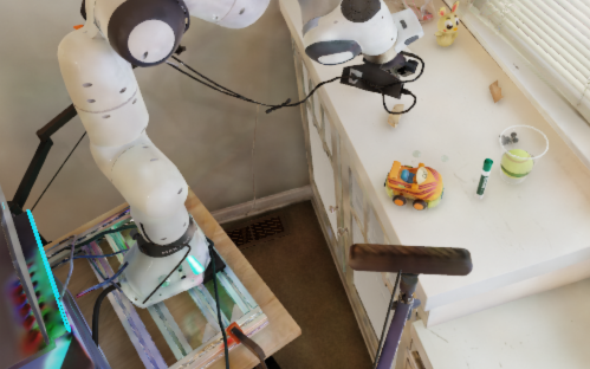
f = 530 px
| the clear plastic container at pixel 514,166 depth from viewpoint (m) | 1.09 |
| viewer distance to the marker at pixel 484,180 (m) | 1.08 |
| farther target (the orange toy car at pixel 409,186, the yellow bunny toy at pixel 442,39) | yellow bunny toy |
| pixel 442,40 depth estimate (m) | 1.44 |
